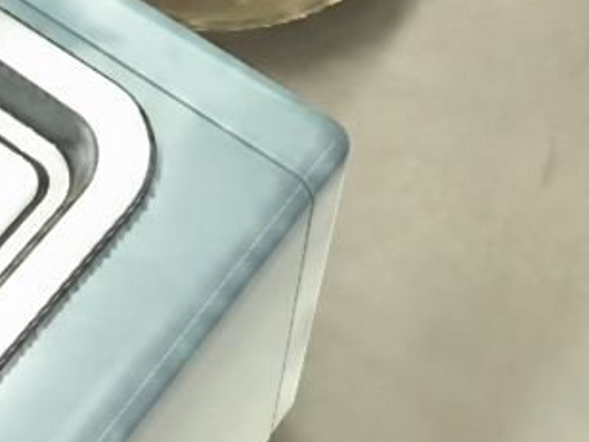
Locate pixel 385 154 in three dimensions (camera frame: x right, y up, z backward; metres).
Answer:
(0.033, 0.025, -0.469)

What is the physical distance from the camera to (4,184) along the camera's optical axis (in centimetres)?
23.9

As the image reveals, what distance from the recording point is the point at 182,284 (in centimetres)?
22.4

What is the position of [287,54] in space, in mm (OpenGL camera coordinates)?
(-2, 64, -484)

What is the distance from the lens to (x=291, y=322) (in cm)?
30.0

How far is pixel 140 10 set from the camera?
0.813 ft

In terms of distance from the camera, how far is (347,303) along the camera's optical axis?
0.443m

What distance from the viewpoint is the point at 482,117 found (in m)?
0.478

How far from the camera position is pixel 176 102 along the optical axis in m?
0.239

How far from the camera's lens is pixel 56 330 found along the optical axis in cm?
21.8

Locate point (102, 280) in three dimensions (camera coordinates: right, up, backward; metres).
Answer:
(-0.034, -0.011, -0.223)

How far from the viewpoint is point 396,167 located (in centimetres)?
46.7
